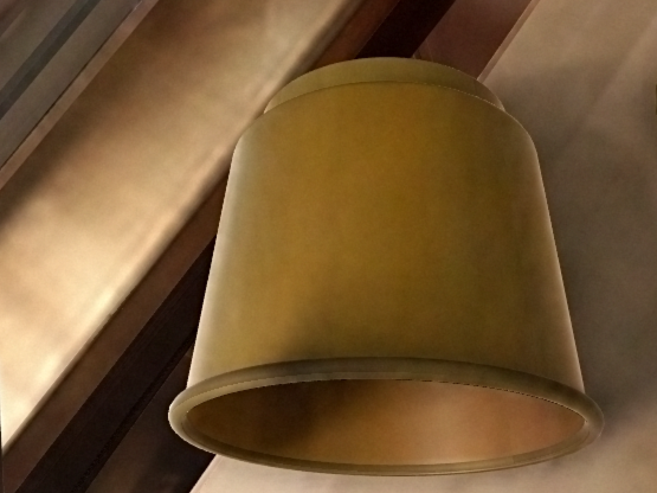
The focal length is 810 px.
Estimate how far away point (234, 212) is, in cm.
13.6
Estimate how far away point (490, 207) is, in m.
0.124
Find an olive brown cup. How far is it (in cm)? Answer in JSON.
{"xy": [366, 263], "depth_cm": 11.5}
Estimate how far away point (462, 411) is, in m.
0.162
